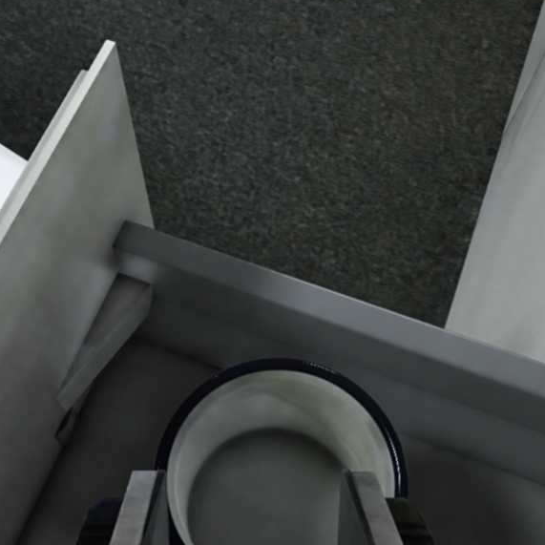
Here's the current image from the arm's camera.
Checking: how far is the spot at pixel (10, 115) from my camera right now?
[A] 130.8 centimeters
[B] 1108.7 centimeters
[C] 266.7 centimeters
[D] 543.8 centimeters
A

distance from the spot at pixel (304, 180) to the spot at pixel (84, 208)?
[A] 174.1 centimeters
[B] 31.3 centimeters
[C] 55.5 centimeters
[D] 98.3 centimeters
D

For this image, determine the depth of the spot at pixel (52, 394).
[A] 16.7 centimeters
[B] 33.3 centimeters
B

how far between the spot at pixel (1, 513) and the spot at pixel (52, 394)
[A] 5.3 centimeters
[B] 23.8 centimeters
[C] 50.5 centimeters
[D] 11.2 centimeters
A

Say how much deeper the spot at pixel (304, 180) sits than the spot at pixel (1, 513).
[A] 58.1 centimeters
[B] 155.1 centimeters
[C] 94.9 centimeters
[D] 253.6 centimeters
C

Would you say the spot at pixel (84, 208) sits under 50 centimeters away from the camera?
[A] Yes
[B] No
A

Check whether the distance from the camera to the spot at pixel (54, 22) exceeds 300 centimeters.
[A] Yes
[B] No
B

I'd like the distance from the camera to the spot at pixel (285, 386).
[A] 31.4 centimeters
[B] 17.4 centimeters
A

